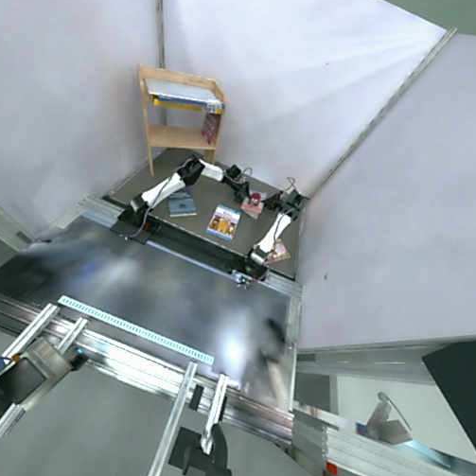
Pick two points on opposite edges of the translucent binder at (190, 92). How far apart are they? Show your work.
True size ≈ 32.3 cm
Edge pixels: (146, 85), (215, 97)
Size in the image = sqrt((215 - 146)^2 + (97 - 85)^2) = 70 px
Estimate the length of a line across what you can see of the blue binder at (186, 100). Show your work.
True size ≈ 31.7 cm
Edge pixels: (157, 97), (226, 106)
Size in the image = sqrt((226 - 157)^2 + (106 - 97)^2) = 70 px
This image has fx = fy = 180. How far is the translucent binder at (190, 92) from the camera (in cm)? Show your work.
Depth = focal length * true size / size in the image = 180 * 32.3 / 70 = 83.1 cm
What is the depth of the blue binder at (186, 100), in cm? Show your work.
Depth = focal length * true size / size in the image = 180 * 31.7 / 70 = 81.5 cm
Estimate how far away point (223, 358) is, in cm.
70.1
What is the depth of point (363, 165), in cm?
90.3
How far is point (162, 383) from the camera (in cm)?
61.3
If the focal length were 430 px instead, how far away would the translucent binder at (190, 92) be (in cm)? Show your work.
Depth = focal length * true size / size in the image = 430 * 32.3 / 70 = 198.4 cm
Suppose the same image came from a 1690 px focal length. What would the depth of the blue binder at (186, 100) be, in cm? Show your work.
Depth = focal length * true size / size in the image = 1690 * 31.7 / 70 = 765.3 cm
